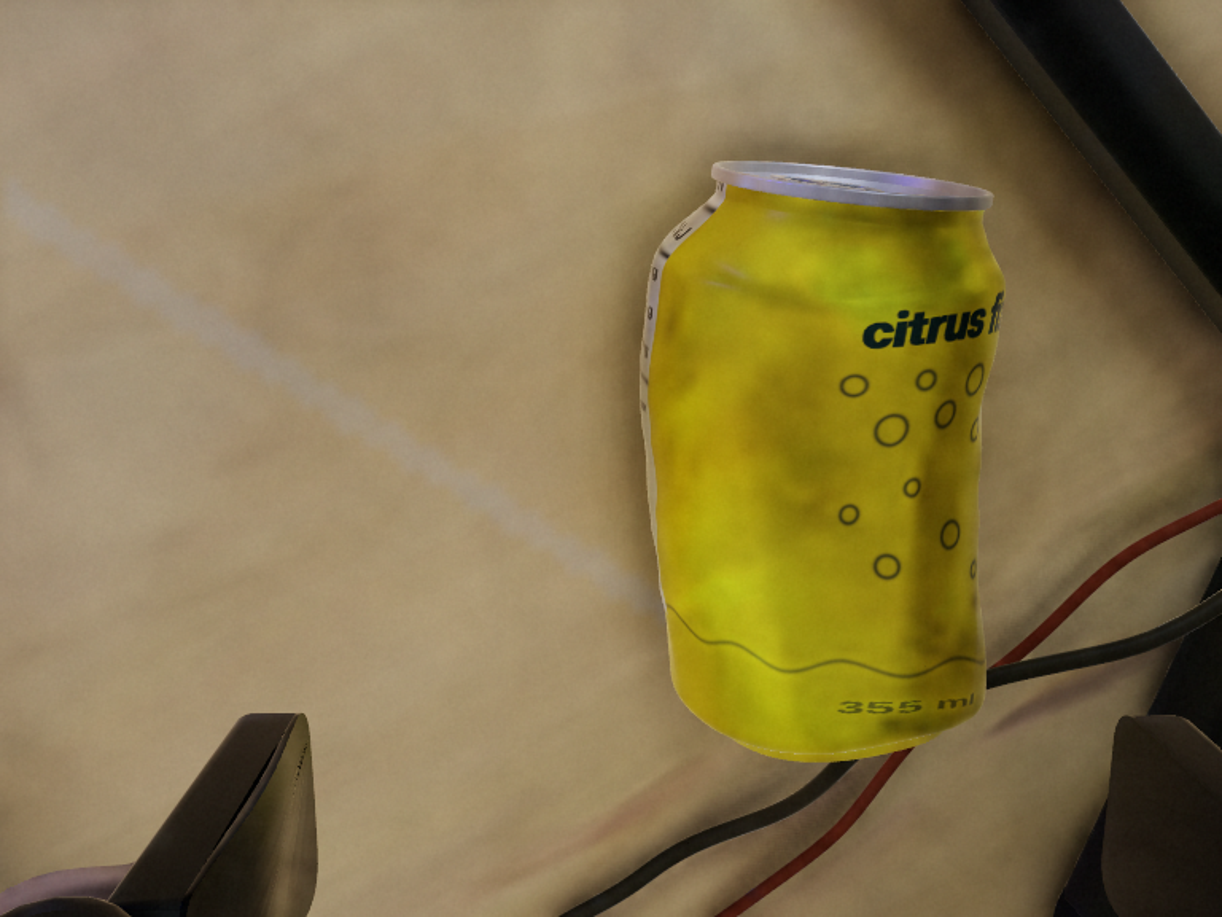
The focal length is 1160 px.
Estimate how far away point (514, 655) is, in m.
0.281
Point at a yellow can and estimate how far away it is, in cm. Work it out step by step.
Location: (802, 507)
Opposite edges: (801, 762), (830, 165)
Size in pixels = √((830 - 801)² + (762 - 165)²) = 598 px
Real size ≈ 11.8 cm
Depth = focal length · real size / size in pixels = 1160 · 11.8 / 598 = 22.9 cm
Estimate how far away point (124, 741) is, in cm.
26.1
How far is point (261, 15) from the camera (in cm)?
22.0
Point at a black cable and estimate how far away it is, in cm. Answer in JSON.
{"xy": [610, 898], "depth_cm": 30.7}
